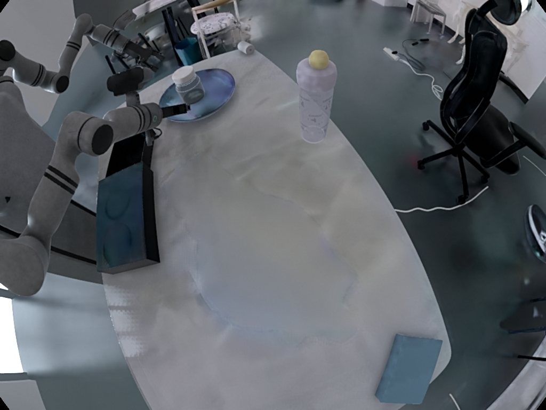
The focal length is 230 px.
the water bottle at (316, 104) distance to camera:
16.0 inches
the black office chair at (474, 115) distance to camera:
28.8 inches
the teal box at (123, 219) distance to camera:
17.3 inches
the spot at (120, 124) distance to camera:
11.7 inches
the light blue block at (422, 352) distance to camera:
11.7 inches
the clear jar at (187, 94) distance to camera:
23.2 inches
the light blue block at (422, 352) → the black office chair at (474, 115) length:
41.7 inches
